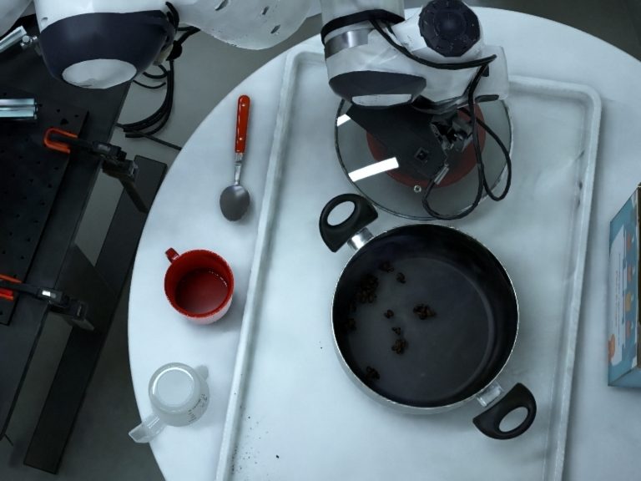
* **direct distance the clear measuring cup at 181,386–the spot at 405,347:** 0.31 metres
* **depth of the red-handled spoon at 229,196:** 1.90 metres
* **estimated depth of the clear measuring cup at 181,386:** 1.76 metres
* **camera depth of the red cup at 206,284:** 1.87 metres
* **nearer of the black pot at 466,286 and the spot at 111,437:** The black pot at 466,286
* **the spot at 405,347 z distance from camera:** 1.85 metres
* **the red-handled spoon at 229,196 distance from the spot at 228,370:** 0.24 metres
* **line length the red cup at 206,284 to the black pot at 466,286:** 0.36 metres
